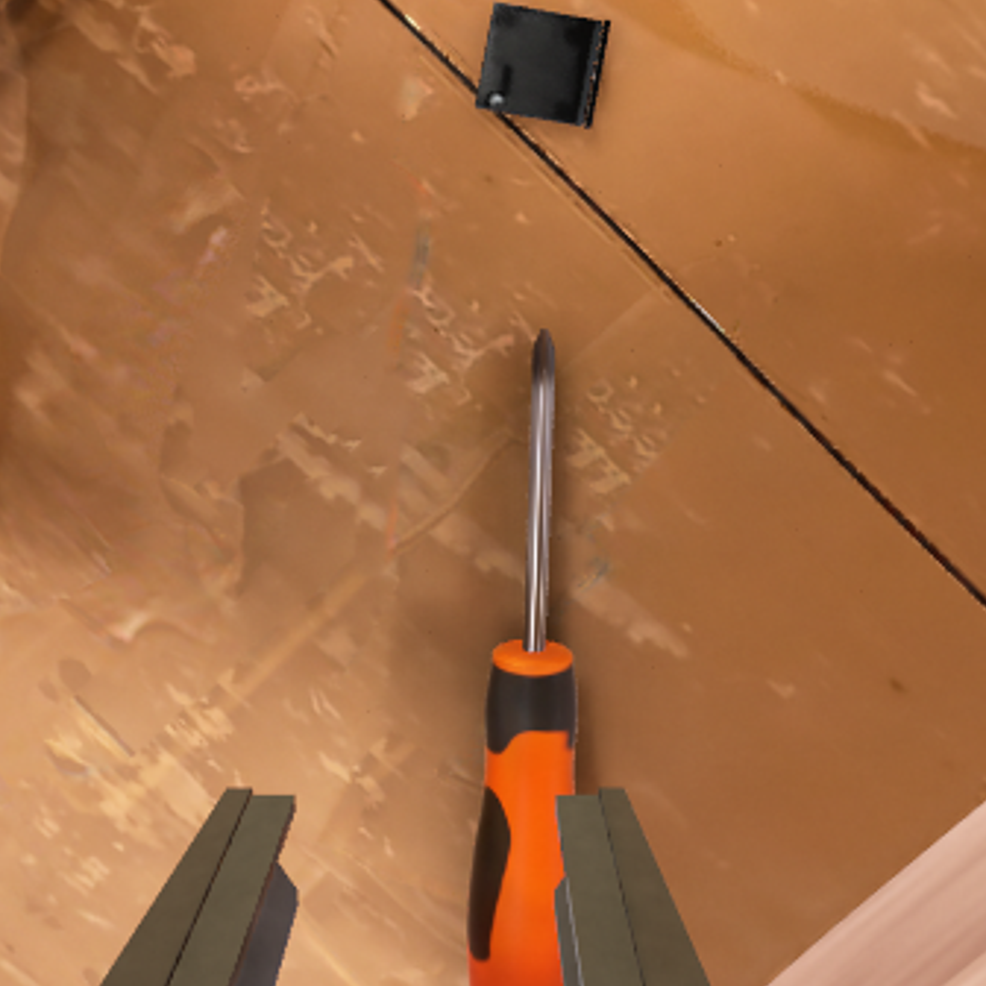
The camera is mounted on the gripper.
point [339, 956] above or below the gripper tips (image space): below
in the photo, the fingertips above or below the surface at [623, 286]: below
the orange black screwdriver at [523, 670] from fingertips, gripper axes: right 20 millimetres, up 10 millimetres and forward 51 millimetres
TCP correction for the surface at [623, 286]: right 44 millimetres and up 97 millimetres
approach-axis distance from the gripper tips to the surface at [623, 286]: 71 millimetres
